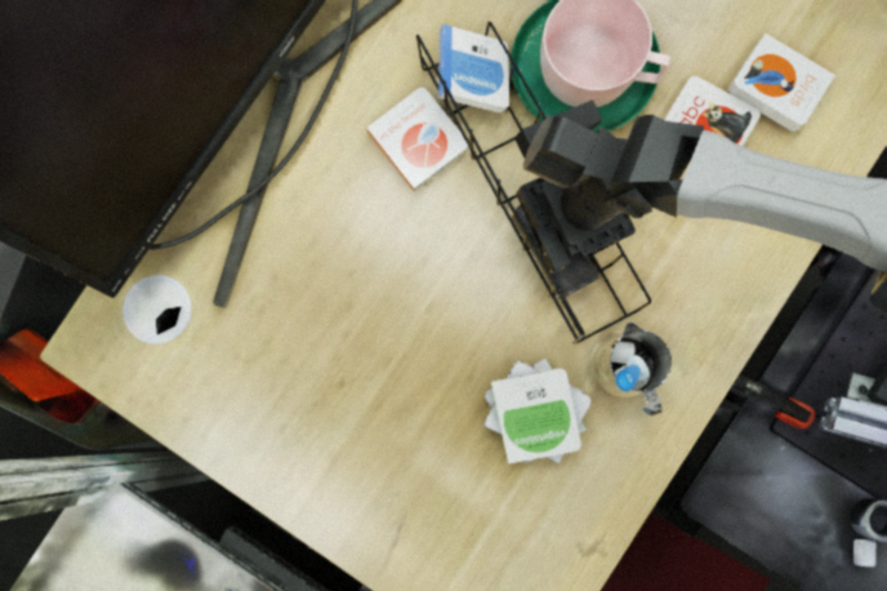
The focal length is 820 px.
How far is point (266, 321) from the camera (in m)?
1.043
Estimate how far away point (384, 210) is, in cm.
104.6
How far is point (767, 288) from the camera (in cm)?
101.2
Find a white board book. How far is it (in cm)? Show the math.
Position in the image: (424, 132)
Opposite edges: (394, 107), (443, 170)
Span in the image = sqrt((443 - 394)^2 + (170 - 107)^2) = 80 px
Physical span: about 10.2 cm
Depth = focal length * physical span / span in the image = 820 * 10.2 / 80 = 104.5 cm
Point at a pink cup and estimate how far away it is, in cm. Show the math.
Position in the image: (596, 40)
Opposite edges: (540, 53), (659, 53)
Span in the image = 659 - 540 = 119 px
Physical span: about 14.1 cm
Depth = focal length * physical span / span in the image = 820 * 14.1 / 119 = 97.2 cm
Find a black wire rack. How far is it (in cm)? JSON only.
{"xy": [500, 203], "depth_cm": 98.6}
